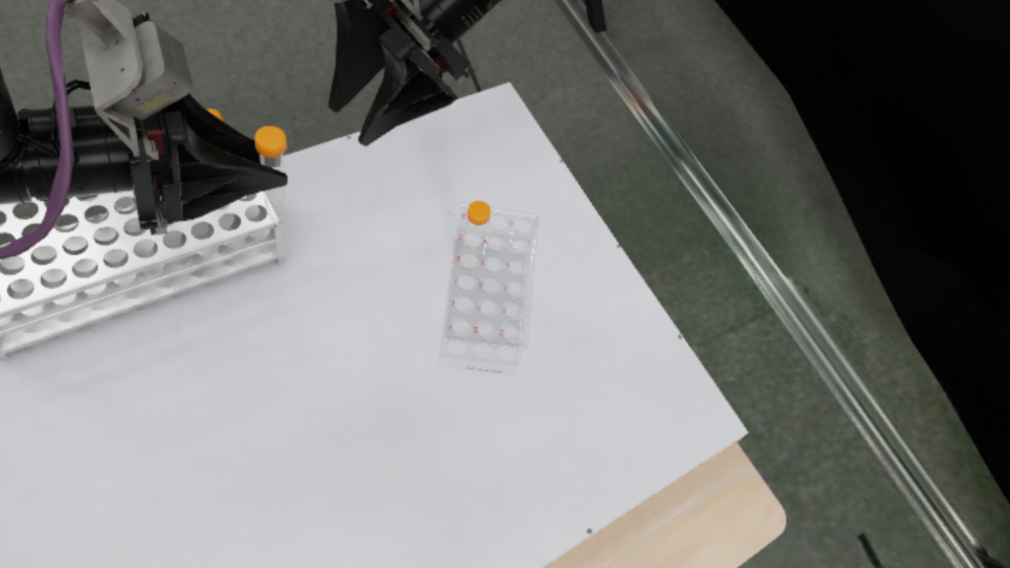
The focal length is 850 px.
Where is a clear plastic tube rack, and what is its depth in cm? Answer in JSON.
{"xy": [468, 339], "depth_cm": 76.7}
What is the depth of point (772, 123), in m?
2.075
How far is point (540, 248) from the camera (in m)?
0.920
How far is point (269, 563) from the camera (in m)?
0.700
